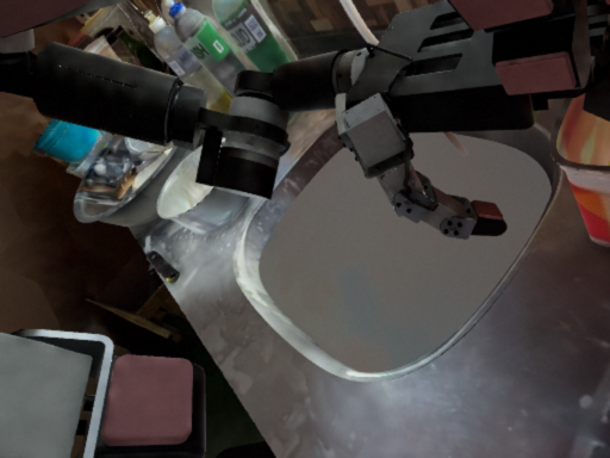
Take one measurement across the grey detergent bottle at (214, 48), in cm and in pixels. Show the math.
Physical size ~ 5.6 cm
Edges: (200, 62), (223, 40)
Size in the image = sqrt((223 - 200)**2 + (62 - 40)**2) = 32 px
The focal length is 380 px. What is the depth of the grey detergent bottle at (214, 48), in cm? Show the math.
Depth = focal length * physical size / size in the image = 380 * 5.6 / 32 = 66.5 cm
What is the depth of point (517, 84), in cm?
14.8
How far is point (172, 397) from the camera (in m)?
0.10
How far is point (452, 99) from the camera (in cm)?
24.8
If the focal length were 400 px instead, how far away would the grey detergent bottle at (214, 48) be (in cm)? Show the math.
Depth = focal length * physical size / size in the image = 400 * 5.6 / 32 = 70.0 cm
